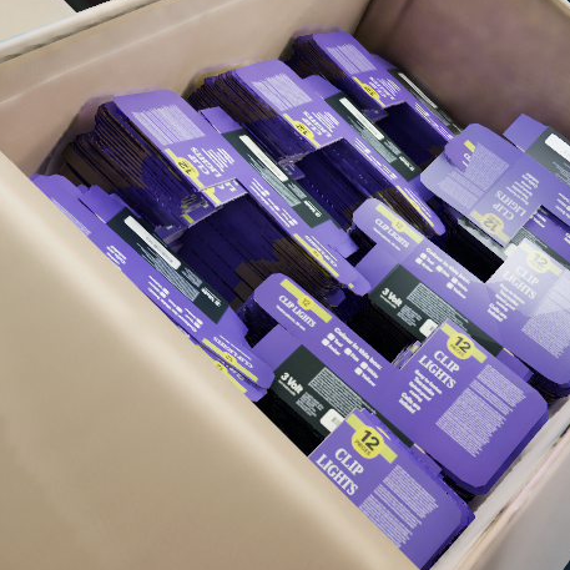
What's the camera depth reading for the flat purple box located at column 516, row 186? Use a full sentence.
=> Relative to the camera, the flat purple box located at column 516, row 186 sits at a depth of 0.977 meters.
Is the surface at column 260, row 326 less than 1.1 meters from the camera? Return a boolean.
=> True
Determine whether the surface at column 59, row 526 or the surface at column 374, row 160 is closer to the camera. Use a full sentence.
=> Measured from the camera, the closer of the surface at column 59, row 526 and the surface at column 374, row 160 is the surface at column 59, row 526.
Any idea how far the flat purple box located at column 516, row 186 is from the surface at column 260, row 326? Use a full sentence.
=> The vector from the flat purple box located at column 516, row 186 to the surface at column 260, row 326 has a length of 0.298 meters.
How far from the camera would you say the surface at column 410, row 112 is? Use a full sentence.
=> The estimated depth of the surface at column 410, row 112 from the camera is 1.047 meters.
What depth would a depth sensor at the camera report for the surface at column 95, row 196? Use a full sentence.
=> The distance between the camera and the surface at column 95, row 196 comes out to 0.788 meters.
